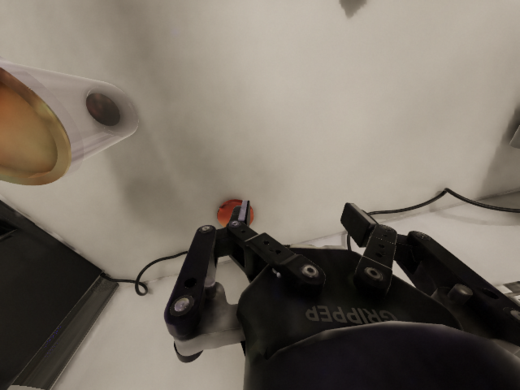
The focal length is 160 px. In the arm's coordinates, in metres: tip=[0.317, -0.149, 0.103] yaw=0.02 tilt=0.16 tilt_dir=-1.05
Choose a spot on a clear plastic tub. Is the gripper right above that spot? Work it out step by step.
Clear plastic tub: at (81, 105)
Spot straight below the gripper: (273, 157)
Gap right in the picture ≈ -0.200 m
Gap up in the picture ≈ 0.083 m
Picture right, in the arm's axes = (cos(yaw), sin(yaw)) = (cos(0.02), sin(0.02)) = (1.000, 0.020)
Picture up, in the arm's axes = (-sin(yaw), cos(yaw)) = (-0.020, 1.000)
Move = gap right × picture right + gap up × picture up = -0.200 × (1.000, 0.020) + 0.083 × (-0.020, 1.000) = (-0.202, 0.079) m
New position = tip + move = (0.317, -0.149) + (-0.202, 0.079) = (0.115, -0.070) m
Distance to move = √((-0.202)² + 0.079²) = 0.217 m
Lined up (within 0.02 m)? 0.217 ≥ 0.02, so no
